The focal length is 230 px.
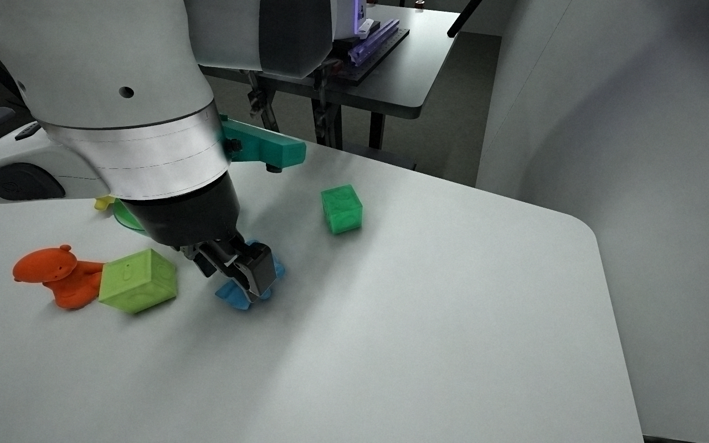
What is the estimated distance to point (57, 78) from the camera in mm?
100

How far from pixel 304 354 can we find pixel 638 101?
701mm

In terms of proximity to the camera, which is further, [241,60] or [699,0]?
[699,0]

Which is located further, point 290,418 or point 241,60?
point 290,418

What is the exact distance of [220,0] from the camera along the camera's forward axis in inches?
5.64

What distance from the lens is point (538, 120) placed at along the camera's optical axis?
84.5 centimetres

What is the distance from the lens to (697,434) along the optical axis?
0.671ft

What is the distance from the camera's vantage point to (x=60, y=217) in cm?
40.2

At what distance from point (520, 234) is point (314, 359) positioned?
1.257 feet

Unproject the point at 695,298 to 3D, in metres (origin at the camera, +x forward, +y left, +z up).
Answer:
(0.238, -0.360, -0.081)

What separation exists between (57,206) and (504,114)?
193.3cm

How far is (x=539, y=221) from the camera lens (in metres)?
0.41

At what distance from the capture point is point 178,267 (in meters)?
0.35

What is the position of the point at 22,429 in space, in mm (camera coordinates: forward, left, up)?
(236, 346, -217)

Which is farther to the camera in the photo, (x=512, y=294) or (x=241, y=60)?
(x=512, y=294)

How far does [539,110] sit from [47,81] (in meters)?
1.20

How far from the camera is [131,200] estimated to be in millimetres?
156
